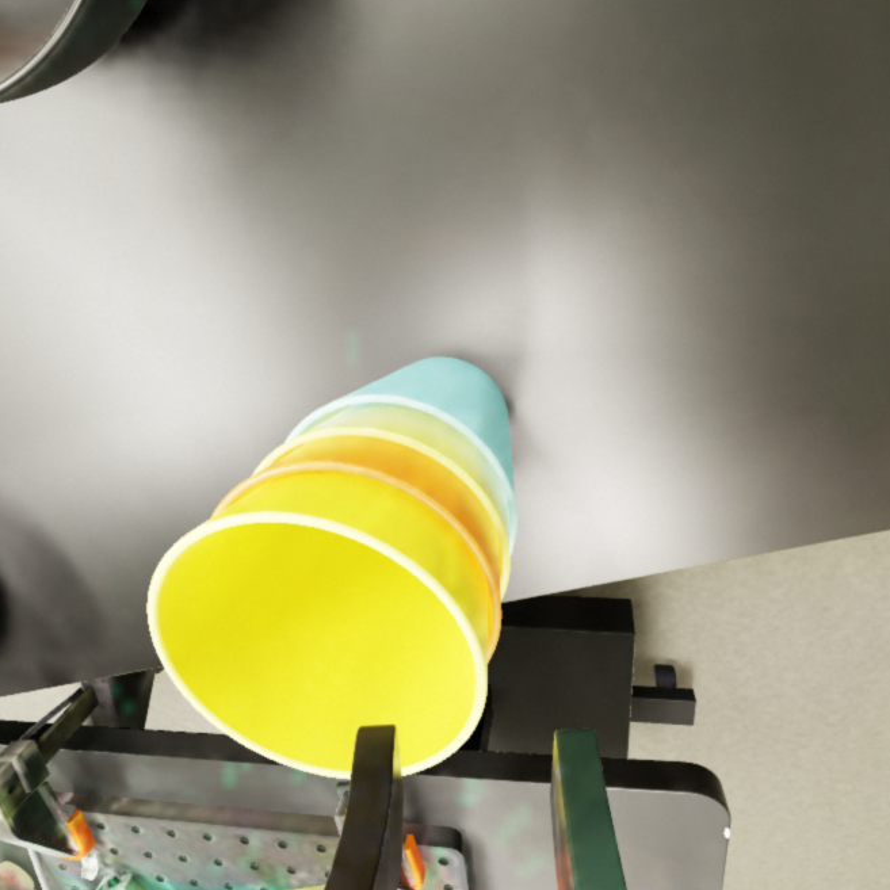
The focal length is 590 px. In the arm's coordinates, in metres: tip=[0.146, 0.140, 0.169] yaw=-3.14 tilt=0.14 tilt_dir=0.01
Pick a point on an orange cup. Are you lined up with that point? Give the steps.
Orange cup: pixel (484, 542)
Going straight down, the gripper lands at: (536, 427)
Offset right in the picture: about -0.005 m
Offset up in the picture: about 0.021 m (measured in the arm's xy plane; from this camera angle, the point appears below the landing spot)
Picture right, in the arm's axes = (cos(yaw), sin(yaw)) = (cos(-3.14), sin(-3.14)) = (-1.000, -0.002)
Picture up, in the arm's axes = (-sin(yaw), cos(yaw)) = (0.002, -1.000)
Move = offset right * picture right + offset up * picture up = -0.005 * (-1.000, -0.002) + 0.021 * (0.002, -1.000) = (0.005, -0.021) m
New position = tip + move = (0.146, 0.140) + (0.005, -0.021) = (0.151, 0.119) m
Length of the move = sqrt(0.005^2 + (-0.021)^2) = 0.022 m
Lined up (within 0.02 m)? 0.022 >= 0.02, so no
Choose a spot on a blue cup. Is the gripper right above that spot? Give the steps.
Blue cup: pixel (442, 392)
Going straight down, the gripper lands at: (536, 427)
Offset right in the picture: about -0.027 m
Offset up in the picture: about 0.037 m
Picture right, in the arm's axes = (cos(yaw), sin(yaw)) = (cos(-3.14), sin(-3.14)) = (-1.000, -0.002)
Picture up, in the arm's axes = (-sin(yaw), cos(yaw)) = (0.002, -1.000)
Move = offset right * picture right + offset up * picture up = -0.027 * (-1.000, -0.002) + 0.037 * (0.002, -1.000) = (0.027, -0.037) m
New position = tip + move = (0.146, 0.140) + (0.027, -0.037) = (0.173, 0.103) m
Length of the move = sqrt(0.027^2 + (-0.037)^2) = 0.046 m
Lined up (within 0.02 m)? 0.046 >= 0.02, so no
